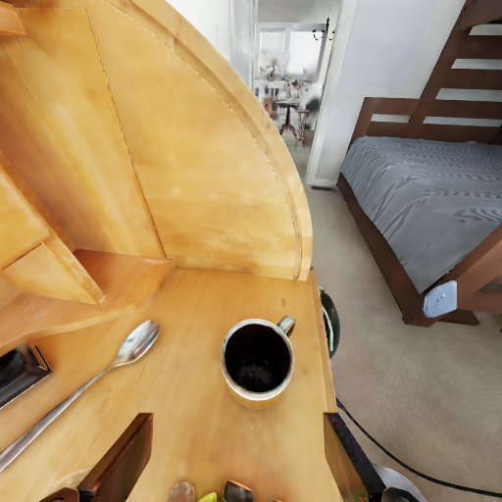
Question: How far would my fingertips travel in a straight line to get to the cup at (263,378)?
Answer: 15.4 cm

Question: How far would my fingertips travel in a straight line to get to the metal spoon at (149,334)?
Answer: 22.6 cm

Question: How far would my fingertips travel in a straight line to get to the black block?
Answer: 29.0 cm

Question: How far would my fingertips travel in a straight line to get to the spot at (25,360)?
Answer: 29.5 cm

